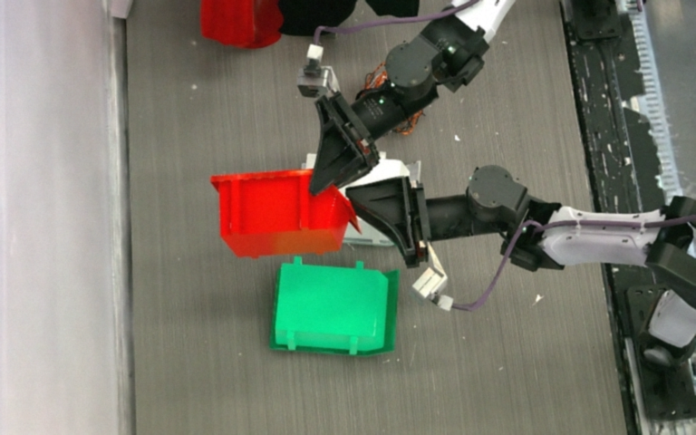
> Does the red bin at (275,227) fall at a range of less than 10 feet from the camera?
yes
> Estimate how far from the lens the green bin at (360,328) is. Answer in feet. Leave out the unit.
5.4
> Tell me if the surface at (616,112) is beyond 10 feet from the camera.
no
